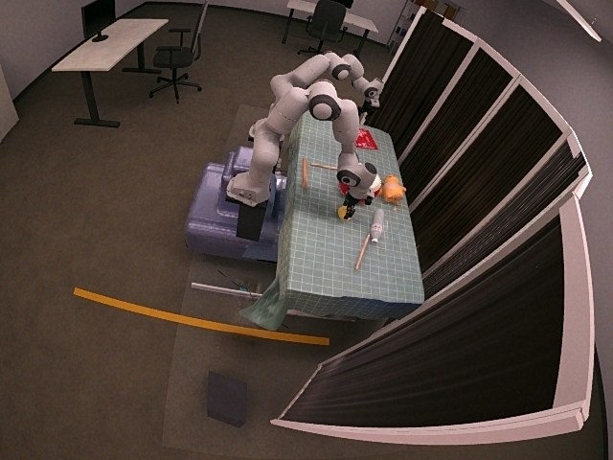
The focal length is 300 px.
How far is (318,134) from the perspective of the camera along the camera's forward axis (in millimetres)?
1955

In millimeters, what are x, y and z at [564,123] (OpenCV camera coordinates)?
(1222, -506, 968)

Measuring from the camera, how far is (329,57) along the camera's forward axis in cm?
146.4

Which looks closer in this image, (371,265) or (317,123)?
(371,265)

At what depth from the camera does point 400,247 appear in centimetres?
158.4

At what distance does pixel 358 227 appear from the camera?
5.199 ft

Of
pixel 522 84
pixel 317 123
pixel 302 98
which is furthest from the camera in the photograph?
pixel 317 123

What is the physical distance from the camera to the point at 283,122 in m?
1.095

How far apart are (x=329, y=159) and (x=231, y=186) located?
2.230ft

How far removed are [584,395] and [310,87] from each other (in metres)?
1.175

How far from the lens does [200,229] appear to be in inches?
67.74

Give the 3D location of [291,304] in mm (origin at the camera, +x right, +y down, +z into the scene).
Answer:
(-72, 361, 1415)

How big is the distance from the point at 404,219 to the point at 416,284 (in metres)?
0.420

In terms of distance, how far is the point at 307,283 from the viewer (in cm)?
132.5

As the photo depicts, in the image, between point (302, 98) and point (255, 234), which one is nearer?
point (302, 98)

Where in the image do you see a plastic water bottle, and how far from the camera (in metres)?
(375, 226), 1.546 metres

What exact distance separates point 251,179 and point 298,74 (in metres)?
0.640

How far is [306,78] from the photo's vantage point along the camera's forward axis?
57.32 inches
